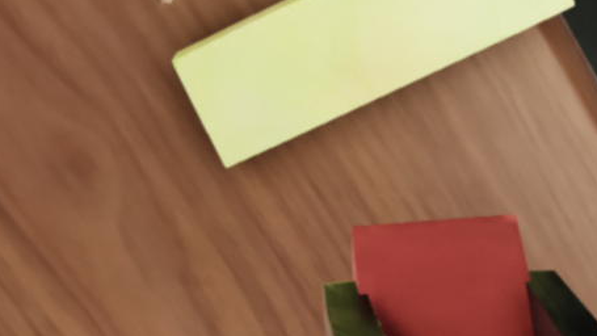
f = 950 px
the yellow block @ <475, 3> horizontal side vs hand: right
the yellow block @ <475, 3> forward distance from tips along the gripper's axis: 0.06 meters
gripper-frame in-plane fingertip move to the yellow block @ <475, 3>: 0.02 meters right, 0.05 meters up
